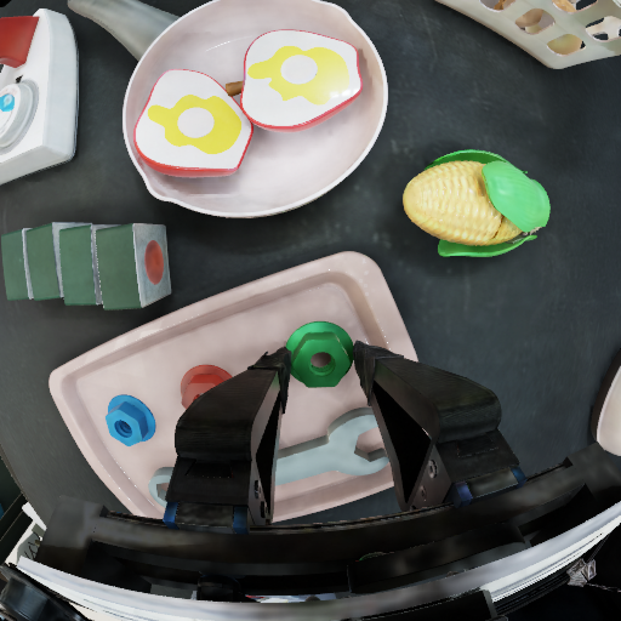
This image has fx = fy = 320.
point (396, 385) camera range:
10 centimeters.
camera-to-white basket at pixel (503, 28) distance:
11 centimeters.
point (265, 195) camera range:
14 centimeters.
the green toy nut at pixel (307, 346) ↔ the white basket at pixel (503, 28) distance:
22 centimeters.
real distance the grey wrench at pixel (335, 449) to point (336, 513):
7 centimeters.
